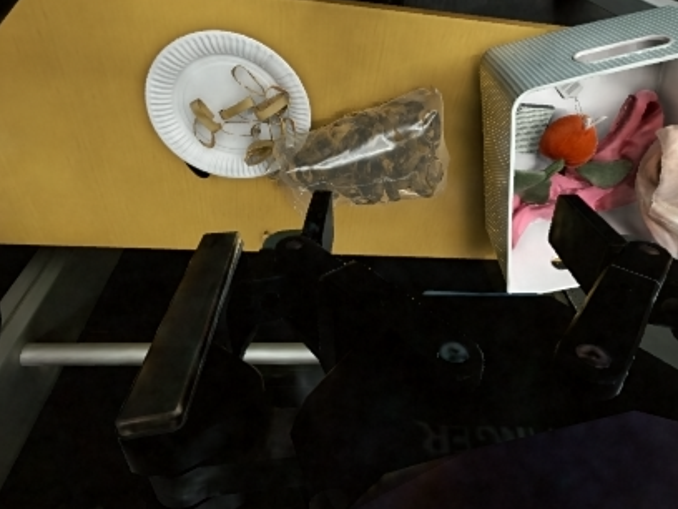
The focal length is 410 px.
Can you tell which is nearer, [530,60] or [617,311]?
[617,311]

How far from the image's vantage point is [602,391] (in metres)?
0.072

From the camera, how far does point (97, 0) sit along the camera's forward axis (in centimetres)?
49.8

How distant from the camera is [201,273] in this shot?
102 millimetres

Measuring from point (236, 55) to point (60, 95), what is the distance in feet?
0.840

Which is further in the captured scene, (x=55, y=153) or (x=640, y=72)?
(x=55, y=153)

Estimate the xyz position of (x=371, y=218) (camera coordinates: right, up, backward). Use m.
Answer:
(0.069, 0.072, -0.762)

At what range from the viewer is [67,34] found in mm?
527

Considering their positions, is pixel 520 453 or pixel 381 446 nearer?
pixel 520 453

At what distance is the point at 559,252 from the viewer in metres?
0.150

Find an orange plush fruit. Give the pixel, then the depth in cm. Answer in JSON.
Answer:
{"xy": [565, 135], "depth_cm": 55.9}

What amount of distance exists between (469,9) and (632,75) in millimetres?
743

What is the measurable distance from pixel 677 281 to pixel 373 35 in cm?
52.0

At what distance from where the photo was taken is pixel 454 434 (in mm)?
71

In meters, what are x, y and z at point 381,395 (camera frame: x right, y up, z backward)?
(0.009, -0.025, -0.079)

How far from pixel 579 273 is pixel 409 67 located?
50.4 cm

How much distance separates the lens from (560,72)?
433 millimetres

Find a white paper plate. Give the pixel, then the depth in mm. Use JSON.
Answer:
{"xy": [190, 54], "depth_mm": 533}

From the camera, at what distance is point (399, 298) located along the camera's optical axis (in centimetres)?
9.1
